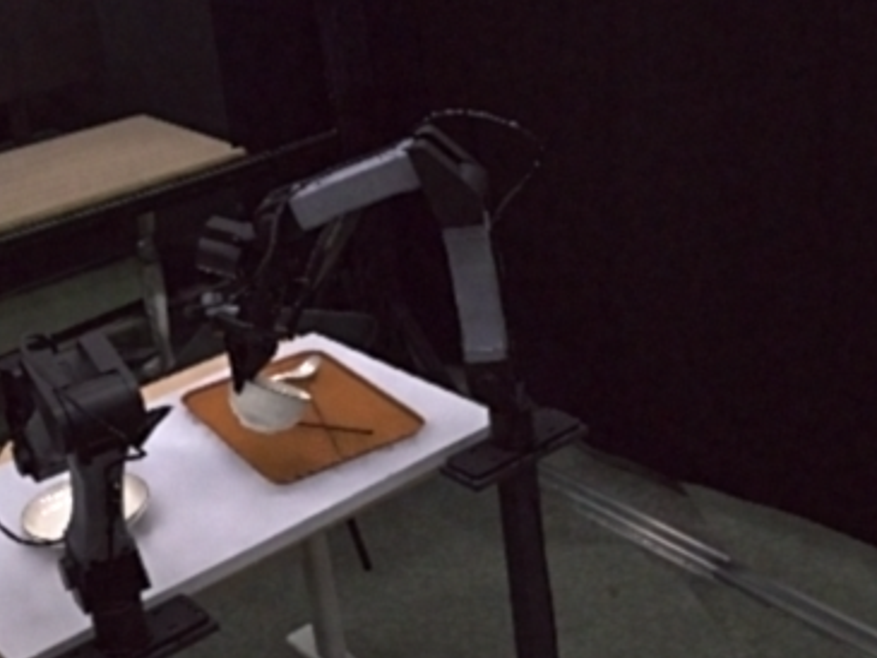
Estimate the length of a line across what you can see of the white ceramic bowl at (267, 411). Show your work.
Actual size ≈ 10.6 cm
Opposite edges: (230, 393), (302, 417)
Size in the image = √((302 - 230)² + (417 - 393)²) = 76 px
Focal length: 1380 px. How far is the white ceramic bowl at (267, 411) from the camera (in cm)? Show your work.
Depth = focal length × actual size / size in the image = 1380 × 10.6 / 76 = 192.5 cm
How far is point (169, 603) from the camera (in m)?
1.669
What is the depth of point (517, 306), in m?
3.177
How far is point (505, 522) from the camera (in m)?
1.966
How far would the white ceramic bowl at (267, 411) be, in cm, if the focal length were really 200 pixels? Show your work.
Depth = focal length × actual size / size in the image = 200 × 10.6 / 76 = 27.9 cm
